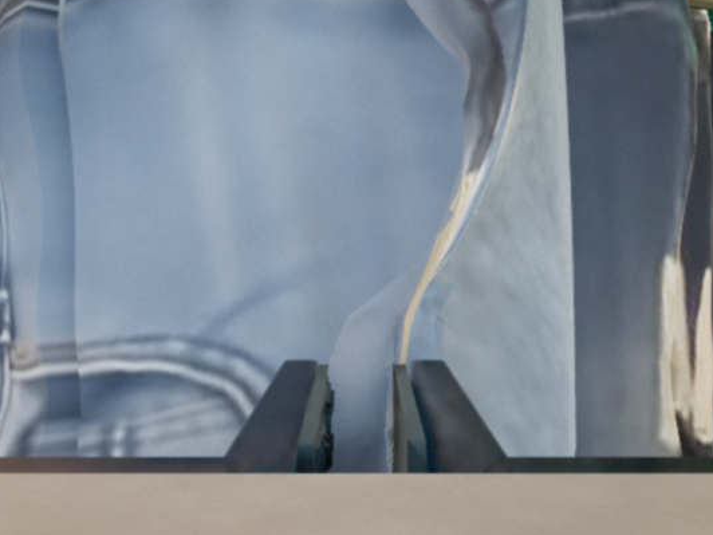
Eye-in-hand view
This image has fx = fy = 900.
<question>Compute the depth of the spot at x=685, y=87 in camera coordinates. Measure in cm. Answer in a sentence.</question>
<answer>The spot at x=685, y=87 is at a depth of 32.6 cm.</answer>
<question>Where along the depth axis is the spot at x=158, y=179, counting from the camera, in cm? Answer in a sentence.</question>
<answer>The spot at x=158, y=179 has a depth from the camera of 23.0 cm.</answer>
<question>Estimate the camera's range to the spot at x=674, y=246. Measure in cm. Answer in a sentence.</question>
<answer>In camera coordinates, the spot at x=674, y=246 has a depth of 31.9 cm.</answer>
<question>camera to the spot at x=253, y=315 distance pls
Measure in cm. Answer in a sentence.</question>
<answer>The image puts the spot at x=253, y=315 at a depth of 22.9 cm.</answer>
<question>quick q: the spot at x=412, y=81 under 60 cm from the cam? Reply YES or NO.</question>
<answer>YES</answer>
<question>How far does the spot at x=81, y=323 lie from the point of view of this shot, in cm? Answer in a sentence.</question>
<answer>Relative to the camera, the spot at x=81, y=323 sits at a depth of 23.1 cm.</answer>
